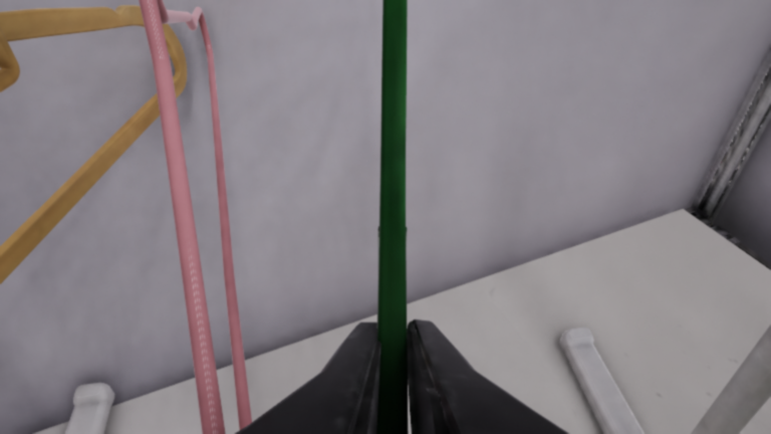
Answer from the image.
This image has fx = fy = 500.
**how much do we shift the wrist sideways to center the fingers on the pink hanger near <164, 74>
Answer in cm.**
5.8 centimeters to the left

**does the gripper need to shift left to line up with the yellow hanger near <85, 173>**
Yes

**Does the TCP fall short of the pink hanger near <164, 74> after 10 centimeters along its heading?**
No

**Is the yellow hanger near <85, 173> beyond where the jaws end up after a 9.2 centimeters advance along their pointing direction?**
Yes

